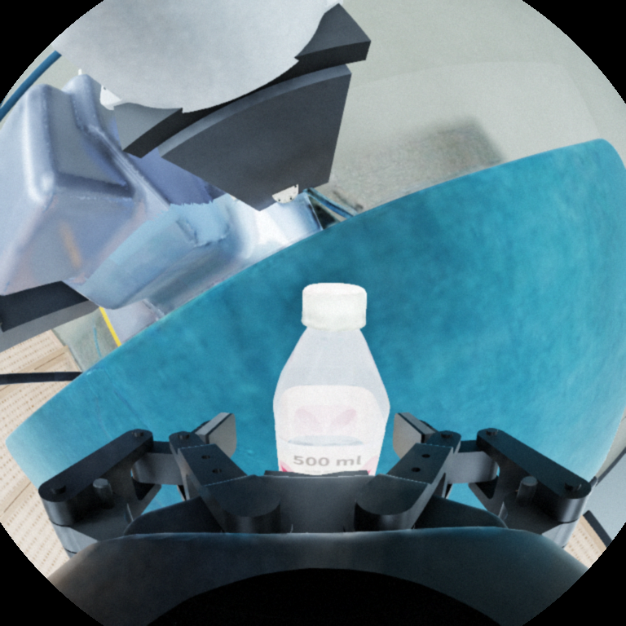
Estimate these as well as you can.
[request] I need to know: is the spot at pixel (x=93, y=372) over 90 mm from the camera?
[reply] yes
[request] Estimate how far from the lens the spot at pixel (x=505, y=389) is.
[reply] It's 172 mm away.
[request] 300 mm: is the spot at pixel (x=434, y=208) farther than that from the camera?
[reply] no
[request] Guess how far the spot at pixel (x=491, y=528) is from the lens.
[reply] Around 13 mm.
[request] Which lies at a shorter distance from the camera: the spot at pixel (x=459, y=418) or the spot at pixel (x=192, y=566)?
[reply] The spot at pixel (x=192, y=566) is closer.
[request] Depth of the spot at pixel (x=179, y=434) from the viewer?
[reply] I'd estimate 81 mm.
